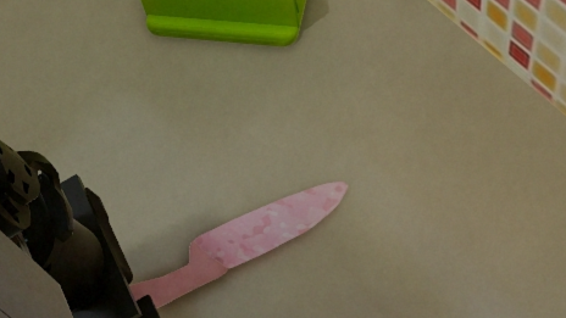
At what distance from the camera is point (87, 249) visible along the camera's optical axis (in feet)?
1.53

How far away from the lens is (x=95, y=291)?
0.48 meters

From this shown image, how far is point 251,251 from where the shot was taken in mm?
590

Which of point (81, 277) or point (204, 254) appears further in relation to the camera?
point (204, 254)

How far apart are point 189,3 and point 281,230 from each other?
0.682 feet

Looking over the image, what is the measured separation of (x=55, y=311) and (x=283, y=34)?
36.9cm

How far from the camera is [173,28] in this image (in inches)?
26.90

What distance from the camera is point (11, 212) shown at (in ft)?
1.23

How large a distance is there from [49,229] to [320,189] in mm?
232

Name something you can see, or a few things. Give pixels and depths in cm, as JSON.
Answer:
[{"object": "pink knife", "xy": [242, 243], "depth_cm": 59.4}]

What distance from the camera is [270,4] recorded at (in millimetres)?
649

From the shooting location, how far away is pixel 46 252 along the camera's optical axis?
1.390 feet

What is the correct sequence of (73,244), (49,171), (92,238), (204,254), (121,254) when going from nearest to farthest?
(49,171), (73,244), (92,238), (121,254), (204,254)

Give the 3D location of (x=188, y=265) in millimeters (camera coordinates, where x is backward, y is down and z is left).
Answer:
(-586, 76, 68)

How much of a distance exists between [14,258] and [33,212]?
99mm

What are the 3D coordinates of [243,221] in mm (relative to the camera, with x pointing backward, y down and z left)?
(-601, 46, 29)

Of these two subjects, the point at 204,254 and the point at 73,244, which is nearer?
the point at 73,244

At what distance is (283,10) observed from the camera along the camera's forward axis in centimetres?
65.1
